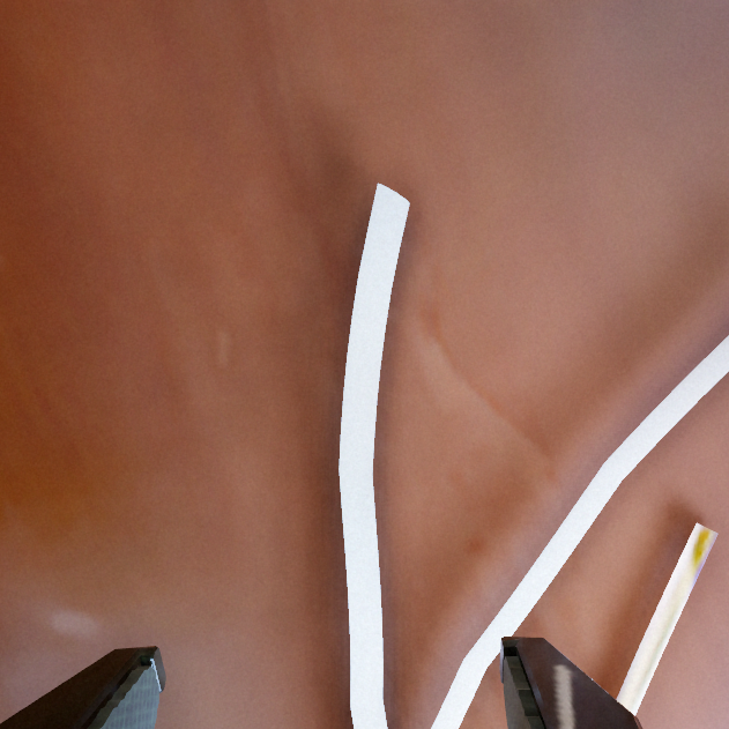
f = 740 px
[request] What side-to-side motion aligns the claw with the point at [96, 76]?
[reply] Left by 0.039 m
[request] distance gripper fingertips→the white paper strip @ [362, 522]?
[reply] 0.031 m
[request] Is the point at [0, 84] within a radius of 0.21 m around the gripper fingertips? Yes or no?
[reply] Yes
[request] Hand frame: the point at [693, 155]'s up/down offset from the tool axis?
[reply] Up by 0.045 m
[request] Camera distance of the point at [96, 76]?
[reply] 0.112 m
